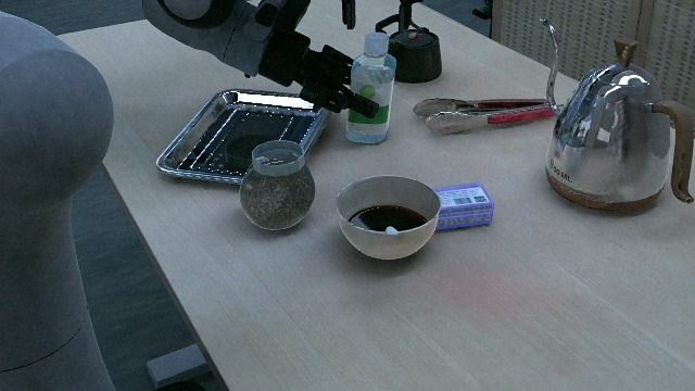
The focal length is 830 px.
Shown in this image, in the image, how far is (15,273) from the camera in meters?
0.54

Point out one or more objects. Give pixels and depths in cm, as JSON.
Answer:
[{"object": "coffee bowl", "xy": [362, 217], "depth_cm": 96.2}, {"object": "silver kettle", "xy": [602, 168], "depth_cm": 96.9}, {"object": "glass jar", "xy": [281, 163], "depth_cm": 96.0}, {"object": "clear bottle", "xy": [368, 67], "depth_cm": 109.8}]

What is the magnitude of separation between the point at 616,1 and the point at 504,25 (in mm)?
418

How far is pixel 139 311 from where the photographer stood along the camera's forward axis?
76.79 inches

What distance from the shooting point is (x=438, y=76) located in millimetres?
1337

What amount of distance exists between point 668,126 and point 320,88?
1.412 feet

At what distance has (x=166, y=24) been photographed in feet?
3.61

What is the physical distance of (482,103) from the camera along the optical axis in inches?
48.16

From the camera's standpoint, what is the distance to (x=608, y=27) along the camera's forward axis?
193.6 cm

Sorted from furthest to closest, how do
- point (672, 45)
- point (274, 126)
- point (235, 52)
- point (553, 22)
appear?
point (553, 22)
point (672, 45)
point (274, 126)
point (235, 52)

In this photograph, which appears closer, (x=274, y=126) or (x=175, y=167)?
(x=175, y=167)

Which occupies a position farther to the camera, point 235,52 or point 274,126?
point 274,126

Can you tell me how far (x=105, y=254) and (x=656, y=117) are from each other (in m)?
1.56

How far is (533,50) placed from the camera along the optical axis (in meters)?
2.20

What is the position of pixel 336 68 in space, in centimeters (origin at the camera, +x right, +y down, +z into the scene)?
(-1.6, -17.5, 114.8)

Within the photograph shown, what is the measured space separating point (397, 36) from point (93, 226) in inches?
48.89

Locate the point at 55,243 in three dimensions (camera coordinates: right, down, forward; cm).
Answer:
(-19.5, 3.2, 55.5)

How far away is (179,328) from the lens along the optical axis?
1.90 m
